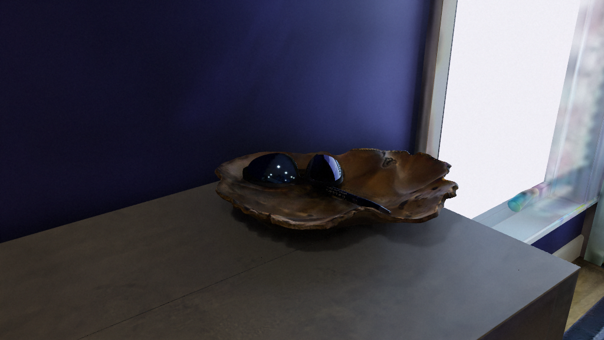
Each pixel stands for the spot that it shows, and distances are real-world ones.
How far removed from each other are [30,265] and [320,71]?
541 mm

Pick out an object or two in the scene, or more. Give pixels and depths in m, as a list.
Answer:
- sunglasses [279, 164]: 0.725 m

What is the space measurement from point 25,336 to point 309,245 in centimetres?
30.7

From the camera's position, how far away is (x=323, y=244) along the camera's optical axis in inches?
26.22

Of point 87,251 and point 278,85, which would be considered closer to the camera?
point 87,251

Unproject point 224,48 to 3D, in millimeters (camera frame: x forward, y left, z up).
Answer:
(809, 111, 174)

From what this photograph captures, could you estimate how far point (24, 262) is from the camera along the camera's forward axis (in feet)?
2.02

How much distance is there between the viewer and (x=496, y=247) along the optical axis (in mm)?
668

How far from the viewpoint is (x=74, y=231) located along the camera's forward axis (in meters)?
0.68

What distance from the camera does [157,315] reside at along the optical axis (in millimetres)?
537

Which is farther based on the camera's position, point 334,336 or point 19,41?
point 19,41

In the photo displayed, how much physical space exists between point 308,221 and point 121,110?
0.30 meters

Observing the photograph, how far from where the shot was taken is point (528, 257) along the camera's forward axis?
64.9cm

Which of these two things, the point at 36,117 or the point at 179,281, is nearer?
the point at 179,281

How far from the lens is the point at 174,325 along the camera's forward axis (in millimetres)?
524

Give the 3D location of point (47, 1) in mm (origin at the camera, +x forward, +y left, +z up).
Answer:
(635, 286, 189)

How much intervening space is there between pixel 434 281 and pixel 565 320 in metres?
0.18

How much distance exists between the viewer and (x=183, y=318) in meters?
0.53
